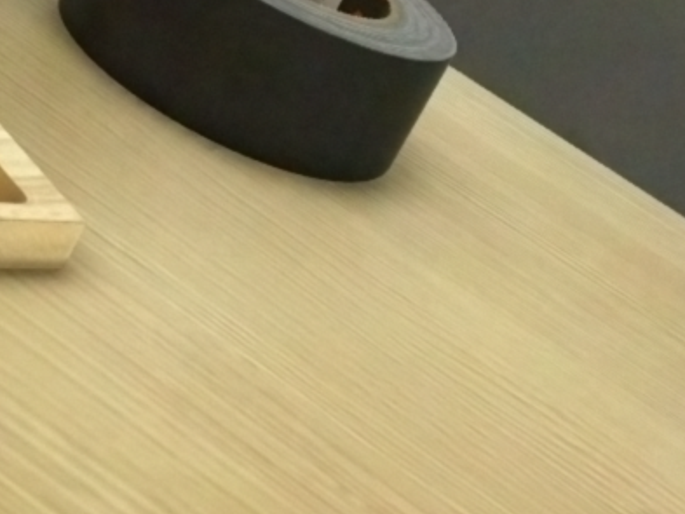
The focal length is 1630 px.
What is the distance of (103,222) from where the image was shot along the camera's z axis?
1.391 feet

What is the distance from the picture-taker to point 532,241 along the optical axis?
22.62 inches

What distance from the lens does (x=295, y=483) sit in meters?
0.362

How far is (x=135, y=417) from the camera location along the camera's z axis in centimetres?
35.3

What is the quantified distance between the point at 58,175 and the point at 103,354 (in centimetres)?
8.2

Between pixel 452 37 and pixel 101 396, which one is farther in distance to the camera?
pixel 452 37

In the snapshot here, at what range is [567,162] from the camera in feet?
2.226

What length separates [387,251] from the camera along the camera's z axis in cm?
50.1

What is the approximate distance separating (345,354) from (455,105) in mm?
262

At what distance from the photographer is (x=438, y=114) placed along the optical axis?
0.648 meters

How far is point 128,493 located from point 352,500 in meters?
0.061

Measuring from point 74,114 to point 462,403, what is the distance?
0.141 metres

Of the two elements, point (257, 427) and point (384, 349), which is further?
point (384, 349)

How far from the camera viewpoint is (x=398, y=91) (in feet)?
1.701

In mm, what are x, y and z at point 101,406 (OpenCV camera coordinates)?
(-52, 32, 350)

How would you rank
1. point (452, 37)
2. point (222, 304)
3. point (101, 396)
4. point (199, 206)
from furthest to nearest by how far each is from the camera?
point (452, 37) → point (199, 206) → point (222, 304) → point (101, 396)

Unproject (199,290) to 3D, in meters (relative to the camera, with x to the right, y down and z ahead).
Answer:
(-0.037, 0.008, 0.418)
